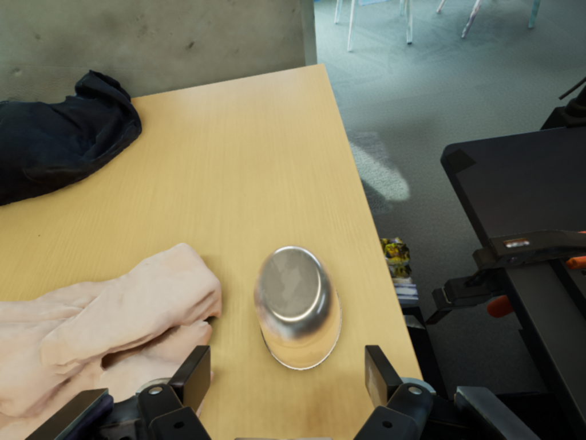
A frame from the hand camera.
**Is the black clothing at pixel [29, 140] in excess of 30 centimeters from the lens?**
Yes.

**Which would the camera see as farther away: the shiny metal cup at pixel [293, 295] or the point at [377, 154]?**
That would be the point at [377, 154].

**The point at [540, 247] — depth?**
Somewhere near 21.6 centimeters.

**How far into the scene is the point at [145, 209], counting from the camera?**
Maybe 35.0 centimeters.

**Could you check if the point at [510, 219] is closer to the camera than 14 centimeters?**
No.

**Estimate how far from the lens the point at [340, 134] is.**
The point at [340, 134] sits about 37.9 centimeters away.

